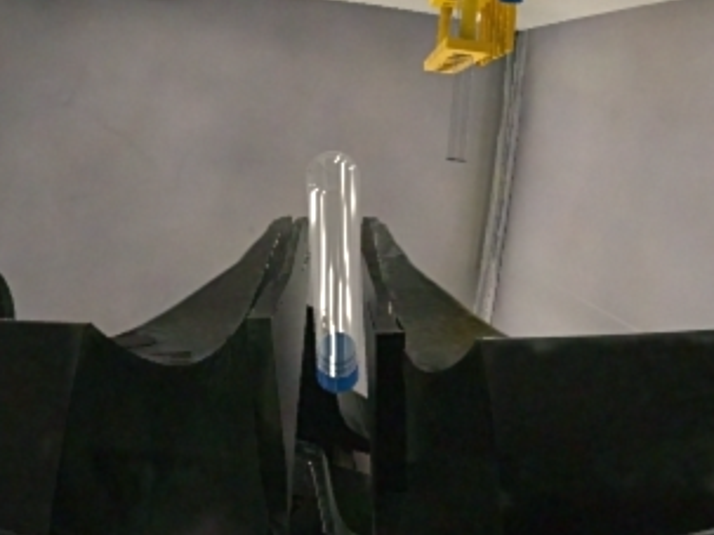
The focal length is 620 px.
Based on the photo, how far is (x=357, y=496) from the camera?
0.272 meters

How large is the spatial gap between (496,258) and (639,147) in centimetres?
37.0

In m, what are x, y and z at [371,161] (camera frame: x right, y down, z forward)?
(0.021, -0.159, 0.926)

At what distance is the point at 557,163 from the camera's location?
840 mm

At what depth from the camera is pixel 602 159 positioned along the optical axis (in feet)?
2.394

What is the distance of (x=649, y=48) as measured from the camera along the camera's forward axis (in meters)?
0.627

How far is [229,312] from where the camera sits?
0.287 feet

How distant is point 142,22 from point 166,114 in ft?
0.459

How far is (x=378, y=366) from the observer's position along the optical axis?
0.239 ft

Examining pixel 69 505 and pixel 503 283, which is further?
pixel 503 283

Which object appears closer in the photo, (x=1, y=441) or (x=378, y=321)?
(x=1, y=441)

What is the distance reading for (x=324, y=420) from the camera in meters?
0.258

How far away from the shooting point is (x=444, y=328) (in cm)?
8.3

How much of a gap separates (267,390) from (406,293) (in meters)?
0.031

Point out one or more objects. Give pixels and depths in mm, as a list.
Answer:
- clear tube [460,137]: 541 mm
- blue capped test tube [331,192]: 126 mm

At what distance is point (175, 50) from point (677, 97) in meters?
0.661

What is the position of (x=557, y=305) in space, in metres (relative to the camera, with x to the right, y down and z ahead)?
(0.275, 0.053, 0.828)

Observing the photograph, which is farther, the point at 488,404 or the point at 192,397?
the point at 192,397
